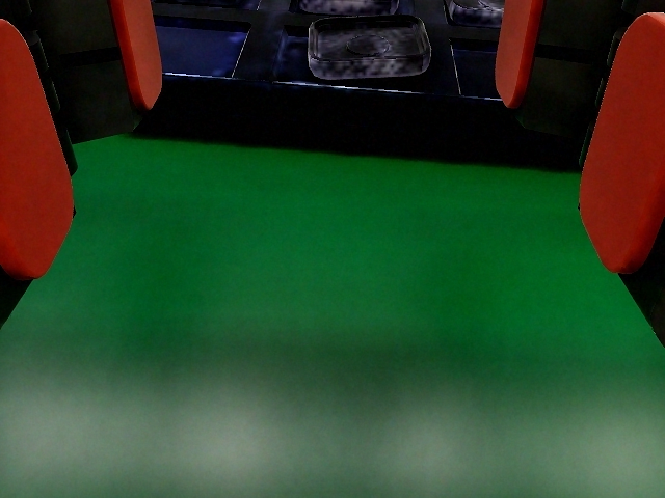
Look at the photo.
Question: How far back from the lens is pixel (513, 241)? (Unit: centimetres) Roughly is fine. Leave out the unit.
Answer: 18

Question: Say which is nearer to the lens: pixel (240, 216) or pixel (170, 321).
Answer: pixel (170, 321)

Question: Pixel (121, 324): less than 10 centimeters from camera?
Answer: nope

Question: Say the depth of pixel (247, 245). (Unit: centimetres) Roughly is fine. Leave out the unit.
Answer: 17

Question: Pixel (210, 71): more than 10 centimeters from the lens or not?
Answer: yep

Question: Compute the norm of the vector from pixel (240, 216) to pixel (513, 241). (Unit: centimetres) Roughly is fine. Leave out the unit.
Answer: 9

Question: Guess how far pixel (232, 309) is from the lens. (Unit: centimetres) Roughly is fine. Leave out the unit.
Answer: 16

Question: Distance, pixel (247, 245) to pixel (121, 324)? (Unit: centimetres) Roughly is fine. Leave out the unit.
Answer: 5

